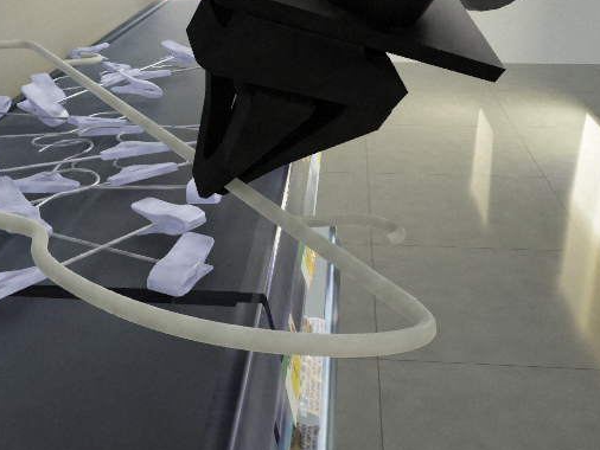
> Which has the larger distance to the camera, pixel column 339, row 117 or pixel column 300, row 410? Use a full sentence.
Looking at pixel column 339, row 117 and pixel column 300, row 410, the one further back is pixel column 300, row 410.
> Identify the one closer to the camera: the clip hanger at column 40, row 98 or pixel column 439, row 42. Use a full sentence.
Of the clip hanger at column 40, row 98 and pixel column 439, row 42, nearest the camera position is pixel column 439, row 42.
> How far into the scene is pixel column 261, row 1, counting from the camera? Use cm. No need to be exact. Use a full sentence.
The photo places pixel column 261, row 1 at a depth of 22 cm.
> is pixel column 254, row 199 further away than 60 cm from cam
no
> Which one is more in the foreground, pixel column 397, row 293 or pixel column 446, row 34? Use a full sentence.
Pixel column 397, row 293 and pixel column 446, row 34 differ in depth, and the closer of them is pixel column 397, row 293.
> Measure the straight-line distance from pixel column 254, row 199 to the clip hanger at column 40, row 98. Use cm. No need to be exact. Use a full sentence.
The distance separating pixel column 254, row 199 and the clip hanger at column 40, row 98 is roughly 57 cm.
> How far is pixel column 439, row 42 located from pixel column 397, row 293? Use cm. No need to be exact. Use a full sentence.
Measured point to point, pixel column 439, row 42 and pixel column 397, row 293 are 8 cm apart.
